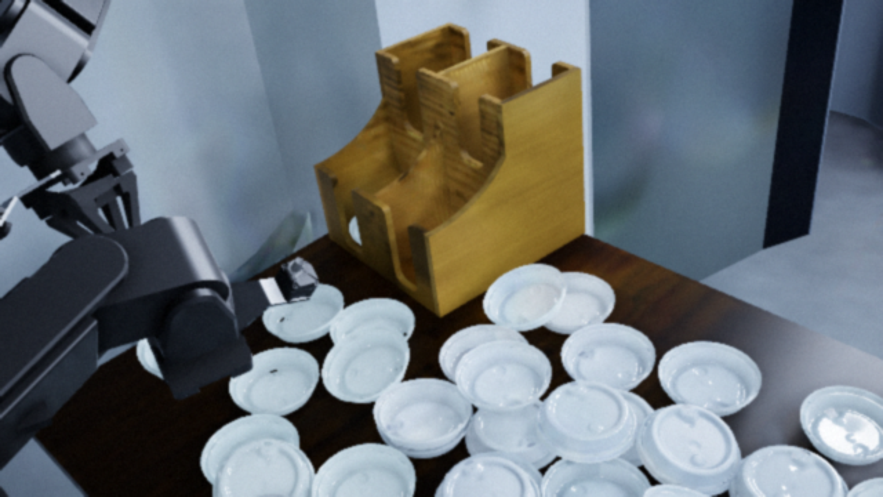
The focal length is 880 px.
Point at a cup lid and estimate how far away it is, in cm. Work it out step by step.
Location: (377, 347)
Opposite edges: (329, 391), (404, 335)
Apparent size = √((404 - 329)² + (391 - 335)²) = 94 px
Real size ≈ 9.1 cm
Depth = focal length × real size / apparent size = 880 × 9.1 / 94 = 85.2 cm
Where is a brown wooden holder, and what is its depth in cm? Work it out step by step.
Location: (427, 196)
Opposite edges: (400, 288), (529, 51)
Apparent size = √((529 - 400)² + (288 - 51)²) = 270 px
Real size ≈ 30.6 cm
Depth = focal length × real size / apparent size = 880 × 30.6 / 270 = 99.7 cm
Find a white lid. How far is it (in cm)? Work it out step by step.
Location: (479, 378)
Opposite edges: (455, 377), (550, 377)
Apparent size = 550 - 455 = 95 px
Real size ≈ 9.0 cm
Depth = focal length × real size / apparent size = 880 × 9.0 / 95 = 83.4 cm
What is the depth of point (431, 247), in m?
0.915
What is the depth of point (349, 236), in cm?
108.7
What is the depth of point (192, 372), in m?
0.677
